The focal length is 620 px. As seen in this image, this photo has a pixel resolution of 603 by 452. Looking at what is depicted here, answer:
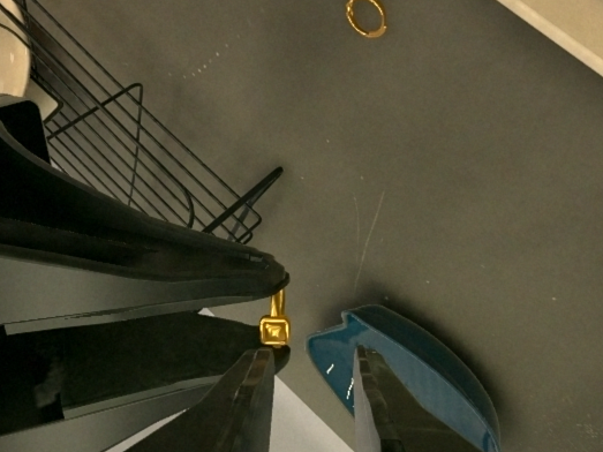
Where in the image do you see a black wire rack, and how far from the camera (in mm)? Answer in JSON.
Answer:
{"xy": [278, 172], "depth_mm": 393}

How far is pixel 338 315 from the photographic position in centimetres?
48.6

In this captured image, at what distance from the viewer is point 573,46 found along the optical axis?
189 mm

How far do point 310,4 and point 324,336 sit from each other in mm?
267

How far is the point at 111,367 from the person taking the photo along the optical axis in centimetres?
15.4

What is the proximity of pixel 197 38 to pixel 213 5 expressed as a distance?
3.4 centimetres

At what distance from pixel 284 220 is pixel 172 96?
0.117 meters

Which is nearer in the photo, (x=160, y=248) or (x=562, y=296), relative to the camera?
(x=160, y=248)

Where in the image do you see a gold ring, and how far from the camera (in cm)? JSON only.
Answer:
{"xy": [352, 19], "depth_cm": 27.8}

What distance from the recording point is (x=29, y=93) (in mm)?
511

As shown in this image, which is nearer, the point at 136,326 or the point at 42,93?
the point at 136,326

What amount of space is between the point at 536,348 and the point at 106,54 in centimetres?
35.6

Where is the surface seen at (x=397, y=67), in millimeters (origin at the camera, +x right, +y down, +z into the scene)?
(43, -72, 282)

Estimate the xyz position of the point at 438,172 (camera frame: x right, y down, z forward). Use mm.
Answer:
(68, -26, 308)

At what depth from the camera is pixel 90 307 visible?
0.132 m

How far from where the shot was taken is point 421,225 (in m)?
0.344

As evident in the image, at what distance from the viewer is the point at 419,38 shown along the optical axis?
264 millimetres

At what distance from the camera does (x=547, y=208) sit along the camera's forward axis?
0.909ft

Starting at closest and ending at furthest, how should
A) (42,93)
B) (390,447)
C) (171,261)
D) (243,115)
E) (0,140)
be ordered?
(390,447)
(171,261)
(0,140)
(243,115)
(42,93)
